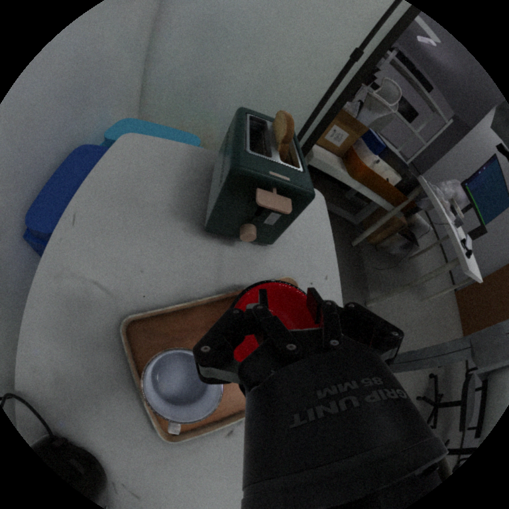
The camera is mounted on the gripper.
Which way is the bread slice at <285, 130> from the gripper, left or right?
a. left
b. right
b
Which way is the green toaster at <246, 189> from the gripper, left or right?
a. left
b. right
a
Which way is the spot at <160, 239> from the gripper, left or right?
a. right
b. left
b
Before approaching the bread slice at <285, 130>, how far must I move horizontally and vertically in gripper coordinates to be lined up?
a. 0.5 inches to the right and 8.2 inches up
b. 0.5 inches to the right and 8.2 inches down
a
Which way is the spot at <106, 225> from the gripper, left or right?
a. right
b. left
b
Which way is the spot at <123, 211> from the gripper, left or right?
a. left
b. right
a
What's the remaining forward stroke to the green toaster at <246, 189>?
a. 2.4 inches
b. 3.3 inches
b
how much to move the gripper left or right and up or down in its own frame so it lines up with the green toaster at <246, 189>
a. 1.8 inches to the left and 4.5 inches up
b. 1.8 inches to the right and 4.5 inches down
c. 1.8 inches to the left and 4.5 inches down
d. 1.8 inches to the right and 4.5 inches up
a
